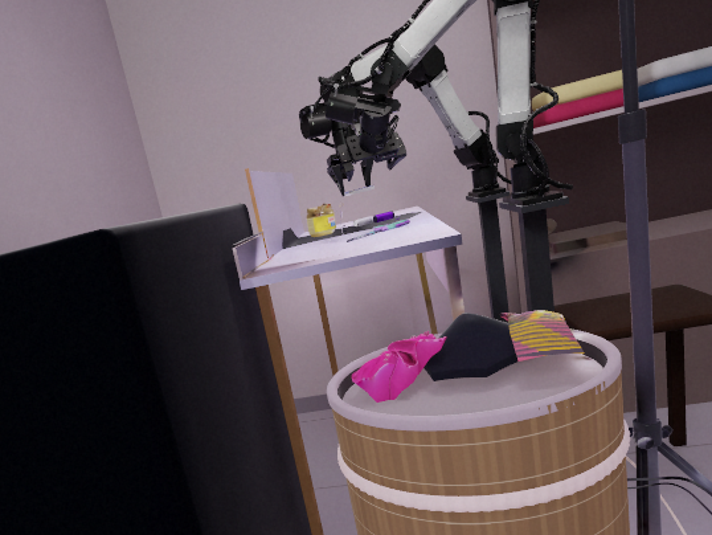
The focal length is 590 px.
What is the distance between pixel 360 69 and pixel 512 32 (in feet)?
1.440

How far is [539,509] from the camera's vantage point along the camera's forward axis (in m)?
0.723

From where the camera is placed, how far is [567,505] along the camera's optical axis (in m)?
0.733

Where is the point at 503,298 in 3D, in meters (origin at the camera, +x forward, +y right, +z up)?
(1.812, 0.413, -0.106)

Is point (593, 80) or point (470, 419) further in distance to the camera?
point (593, 80)

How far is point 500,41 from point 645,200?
43.2 centimetres

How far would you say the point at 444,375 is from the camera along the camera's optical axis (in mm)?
850

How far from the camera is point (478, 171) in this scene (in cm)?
176.3

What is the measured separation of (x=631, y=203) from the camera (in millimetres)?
995

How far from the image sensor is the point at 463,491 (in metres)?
0.720

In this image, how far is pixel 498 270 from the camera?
1802 millimetres

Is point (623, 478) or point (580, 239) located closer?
point (623, 478)

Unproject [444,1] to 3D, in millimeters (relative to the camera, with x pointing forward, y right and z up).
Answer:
(1251, 148, 469)

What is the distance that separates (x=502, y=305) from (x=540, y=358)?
2.903 feet

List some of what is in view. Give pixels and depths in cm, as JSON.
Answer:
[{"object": "striped colourful cloth", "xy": [535, 340], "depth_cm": 86.1}, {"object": "stool", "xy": [678, 307], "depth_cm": 151.3}, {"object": "black tripod stand", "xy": [638, 254], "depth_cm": 100.2}, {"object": "woven basket", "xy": [511, 495], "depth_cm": 71.4}, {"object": "pink garment", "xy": [391, 378], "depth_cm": 86.5}]

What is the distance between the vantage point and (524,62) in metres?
1.244

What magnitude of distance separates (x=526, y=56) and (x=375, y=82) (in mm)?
270

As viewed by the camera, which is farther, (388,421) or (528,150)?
(528,150)
